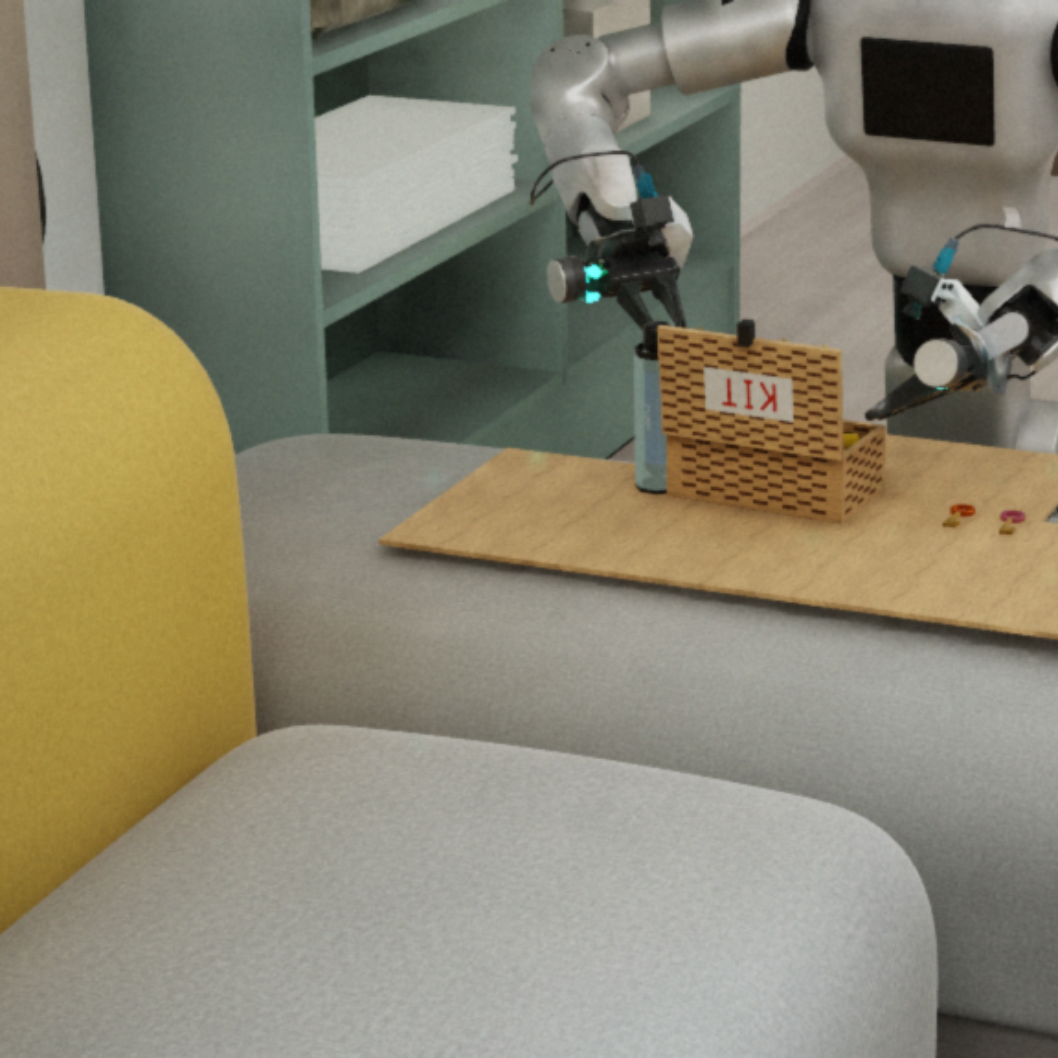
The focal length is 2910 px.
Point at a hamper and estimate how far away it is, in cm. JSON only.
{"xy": [783, 447], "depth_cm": 253.1}
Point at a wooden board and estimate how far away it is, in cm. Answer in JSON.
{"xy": [572, 517], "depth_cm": 255.6}
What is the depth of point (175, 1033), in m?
1.762
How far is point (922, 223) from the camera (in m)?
2.843
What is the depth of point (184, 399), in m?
2.205
